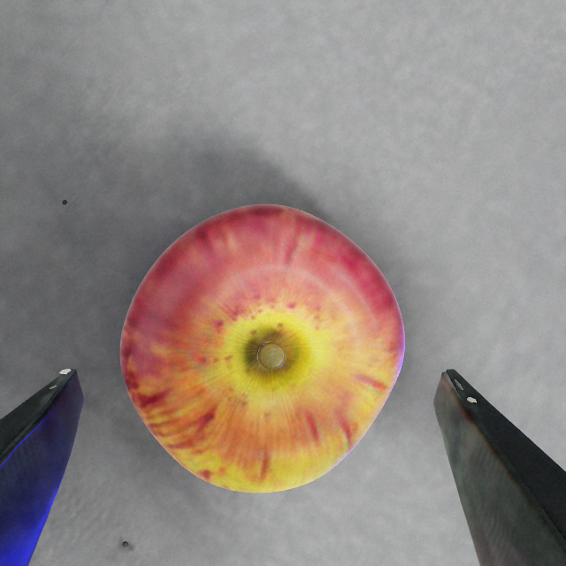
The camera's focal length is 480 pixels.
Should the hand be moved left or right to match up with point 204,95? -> Left
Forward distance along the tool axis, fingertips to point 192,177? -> 2.8 inches
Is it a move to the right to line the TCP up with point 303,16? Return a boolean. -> True
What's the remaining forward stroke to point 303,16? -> 3.9 inches
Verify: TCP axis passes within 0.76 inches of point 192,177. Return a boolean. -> False
